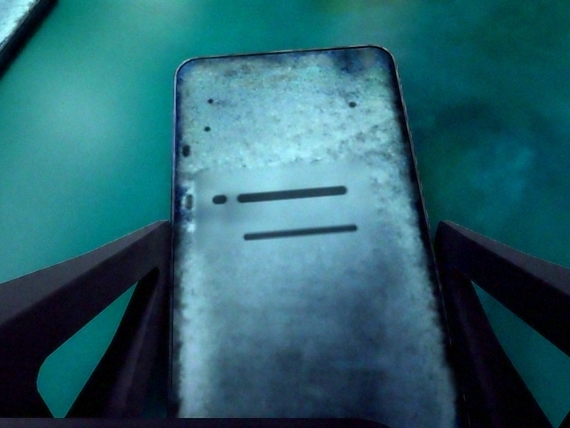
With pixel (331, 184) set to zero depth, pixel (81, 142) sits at 41 mm.
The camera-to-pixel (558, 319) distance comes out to 64 mm.
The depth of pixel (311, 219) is 120 mm.
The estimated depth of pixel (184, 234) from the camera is 120 mm.
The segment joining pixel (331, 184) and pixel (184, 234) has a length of 47 mm.
